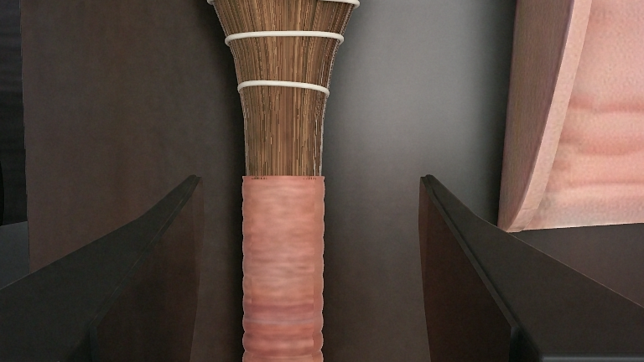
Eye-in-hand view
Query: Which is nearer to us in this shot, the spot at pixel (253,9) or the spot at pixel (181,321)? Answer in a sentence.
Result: Between the spot at pixel (253,9) and the spot at pixel (181,321), the one closer to the camera is the spot at pixel (181,321).
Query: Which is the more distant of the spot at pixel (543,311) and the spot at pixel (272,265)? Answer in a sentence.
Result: Checking the spot at pixel (543,311) against the spot at pixel (272,265), the farther from the camera turns out to be the spot at pixel (272,265).
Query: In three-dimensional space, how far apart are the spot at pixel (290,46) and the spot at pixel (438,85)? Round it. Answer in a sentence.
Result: The spot at pixel (290,46) and the spot at pixel (438,85) are 6 cm apart.
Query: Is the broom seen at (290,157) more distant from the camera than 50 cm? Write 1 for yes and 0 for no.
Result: 0
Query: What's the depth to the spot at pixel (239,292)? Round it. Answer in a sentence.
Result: In camera coordinates, the spot at pixel (239,292) has a depth of 27 cm.
